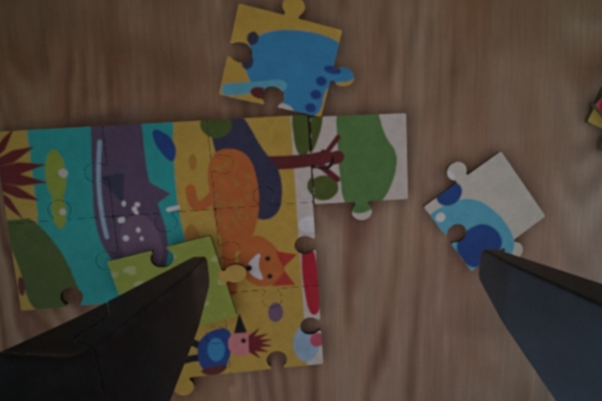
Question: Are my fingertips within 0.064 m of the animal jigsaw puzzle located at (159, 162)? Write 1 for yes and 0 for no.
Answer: 0

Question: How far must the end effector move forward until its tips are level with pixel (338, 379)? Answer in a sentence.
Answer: Pixel (338, 379) lies ahead of the gripper tips, along the gripper axis, by 0.083 m.

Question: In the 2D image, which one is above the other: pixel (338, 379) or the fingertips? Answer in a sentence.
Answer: In the 2D image, the fingertips are above pixel (338, 379).

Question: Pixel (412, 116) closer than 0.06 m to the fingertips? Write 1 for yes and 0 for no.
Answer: 0

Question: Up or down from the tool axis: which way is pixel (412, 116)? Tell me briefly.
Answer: It's up in the gripper's frame.

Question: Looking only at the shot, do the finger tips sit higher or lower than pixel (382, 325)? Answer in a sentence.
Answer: The finger tips are higher in the shot.

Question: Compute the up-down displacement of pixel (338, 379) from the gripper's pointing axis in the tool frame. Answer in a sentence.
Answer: Measured in the wrist cam image, pixel (338, 379)'s vertical distance from the end effector's aim line is 0.126 m down.

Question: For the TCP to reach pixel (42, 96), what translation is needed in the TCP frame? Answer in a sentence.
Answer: In gripper coordinates, the offset from the fingertips to pixel (42, 96) is 0.157 m left, 0.051 m up and 0.094 m forward.

